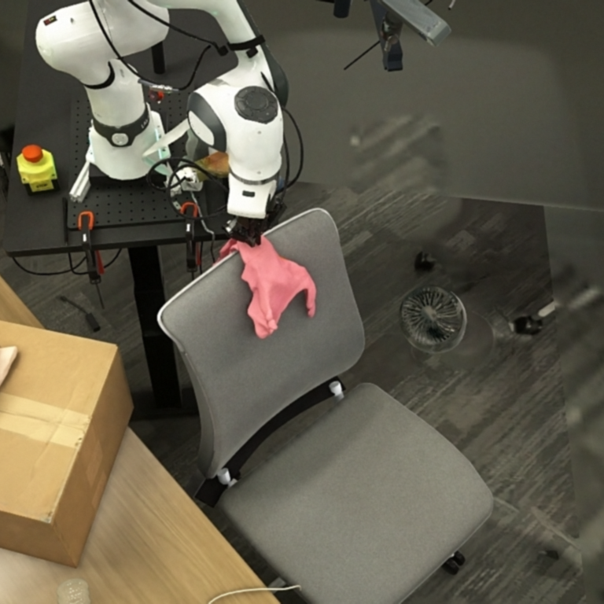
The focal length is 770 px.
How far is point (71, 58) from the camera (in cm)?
142.7
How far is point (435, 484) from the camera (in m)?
1.725
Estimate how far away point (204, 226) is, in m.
1.682
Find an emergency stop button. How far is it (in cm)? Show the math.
Pixel: (36, 176)
Endpoints: (31, 144), (42, 194)
Size in pixels = sqrt((42 - 31)^2 + (194 - 144)^2) = 51 px
True size: about 11.2 cm
Distance = focal length * true size / size in pixels = 770 * 11.2 / 51 = 169.1 cm
